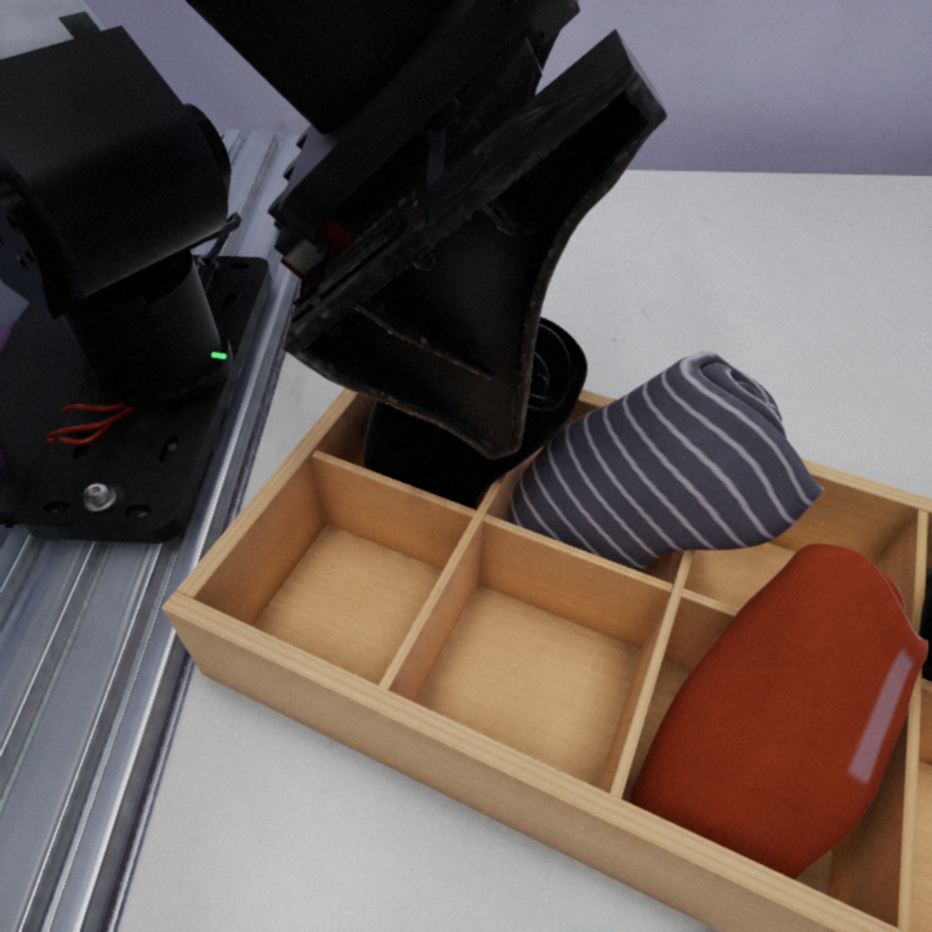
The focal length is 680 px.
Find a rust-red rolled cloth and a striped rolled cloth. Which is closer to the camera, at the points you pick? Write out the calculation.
Rust-red rolled cloth: at (790, 689), depth ≈ 19.7 cm
Striped rolled cloth: at (706, 439), depth ≈ 22.3 cm
Comparison: 19.7 < 22.3
Answer: rust-red rolled cloth
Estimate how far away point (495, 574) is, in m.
0.27
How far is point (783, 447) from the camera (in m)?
0.21
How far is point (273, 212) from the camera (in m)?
0.17
